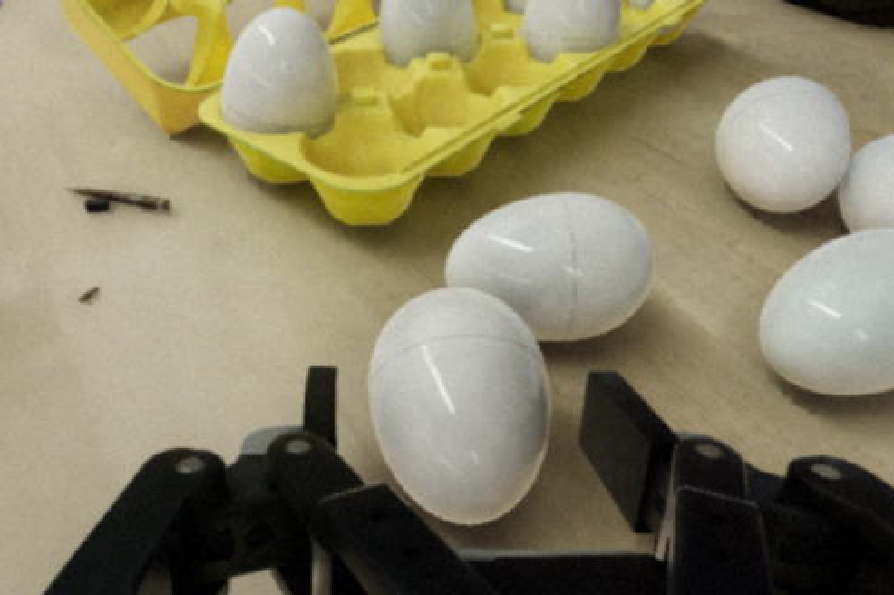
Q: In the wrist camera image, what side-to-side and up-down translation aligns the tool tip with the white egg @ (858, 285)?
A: Right 107 mm, up 26 mm
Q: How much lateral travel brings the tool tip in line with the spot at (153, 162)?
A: Left 111 mm
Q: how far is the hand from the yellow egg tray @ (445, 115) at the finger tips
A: 158 mm
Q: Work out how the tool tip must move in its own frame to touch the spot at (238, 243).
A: Left 69 mm, up 20 mm, forward 90 mm
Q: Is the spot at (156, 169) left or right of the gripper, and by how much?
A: Left 109 mm
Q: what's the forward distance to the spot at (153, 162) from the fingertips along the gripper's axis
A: 143 mm
